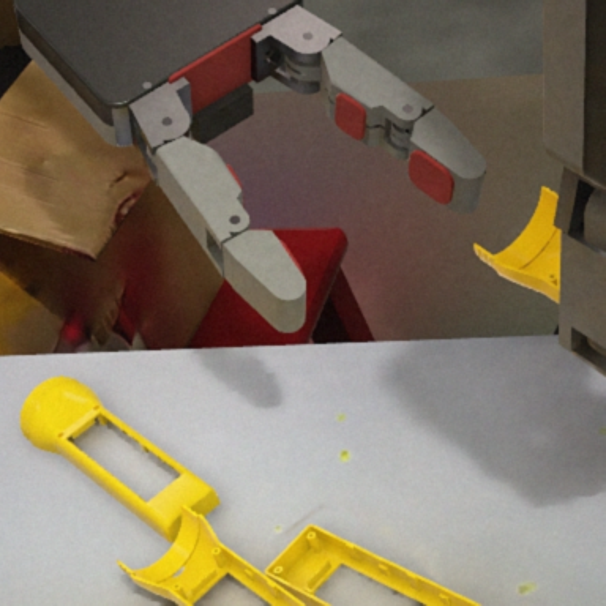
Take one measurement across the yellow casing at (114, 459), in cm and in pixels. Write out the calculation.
Real size ≈ 4.1 cm
Edge pixels: (96, 483), (138, 432)
Size in the image = sqrt((138 - 96)^2 + (483 - 432)^2) = 66 px
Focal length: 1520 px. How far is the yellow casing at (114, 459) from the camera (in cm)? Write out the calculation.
Depth = focal length * real size / size in the image = 1520 * 4.1 / 66 = 94.4 cm
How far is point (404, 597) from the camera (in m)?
0.802
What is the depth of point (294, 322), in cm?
81.2
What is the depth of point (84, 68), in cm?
87.3
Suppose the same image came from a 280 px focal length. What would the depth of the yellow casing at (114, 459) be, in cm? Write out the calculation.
Depth = focal length * real size / size in the image = 280 * 4.1 / 66 = 17.4 cm
